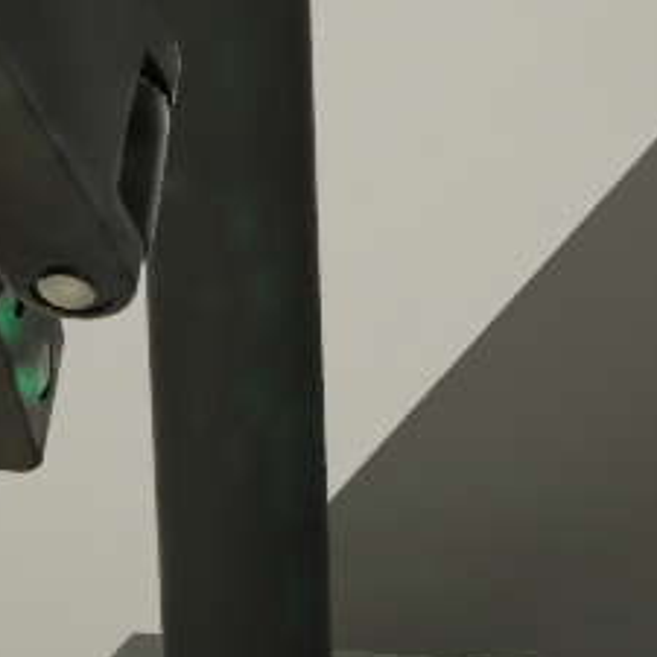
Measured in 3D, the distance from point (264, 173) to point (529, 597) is 14.4 cm.
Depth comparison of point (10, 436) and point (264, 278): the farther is point (264, 278).
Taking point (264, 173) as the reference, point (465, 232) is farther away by 155.9 cm.
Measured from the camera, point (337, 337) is 249.2 cm away.
